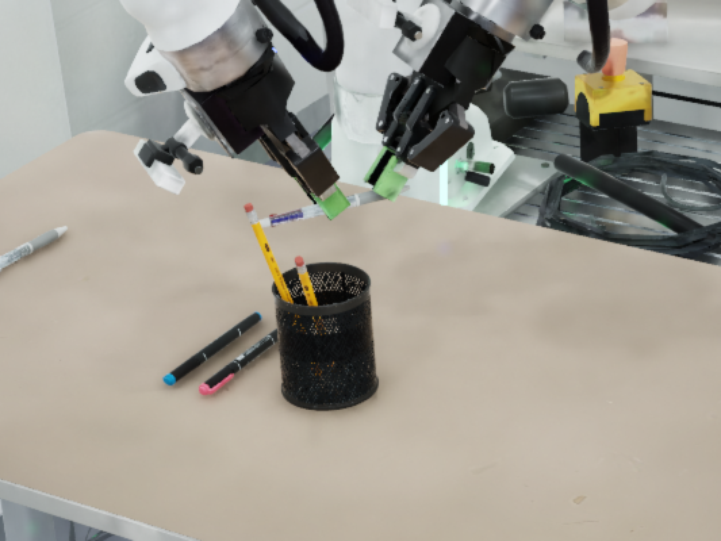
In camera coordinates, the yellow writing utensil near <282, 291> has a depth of 2.2 m.
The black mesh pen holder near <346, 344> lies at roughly 2.2 m from the camera.
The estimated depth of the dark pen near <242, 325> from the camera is 2.3 m.
